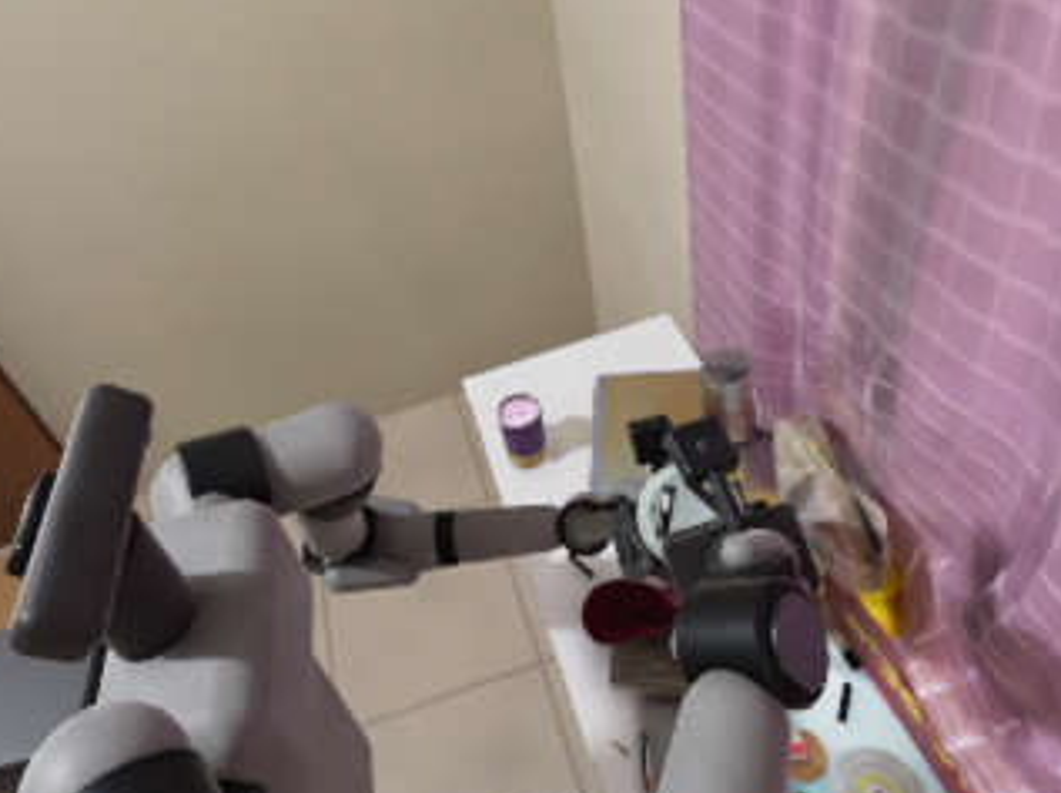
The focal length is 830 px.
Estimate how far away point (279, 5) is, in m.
1.69
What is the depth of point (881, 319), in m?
0.76
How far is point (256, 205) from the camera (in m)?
1.94
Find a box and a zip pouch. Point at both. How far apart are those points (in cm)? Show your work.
Box: at (885, 600), depth ≈ 90.0 cm
Zip pouch: at (838, 533), depth ≈ 87.6 cm
Difference in the image plane ≈ 10.0 cm
Depth difference = 90.0 - 87.6 = 2.4 cm
Straight-line distance = sqrt(difference in the image plane^2 + depth difference^2) = sqrt(10.0^2 + 2.4^2) = 10.3 cm
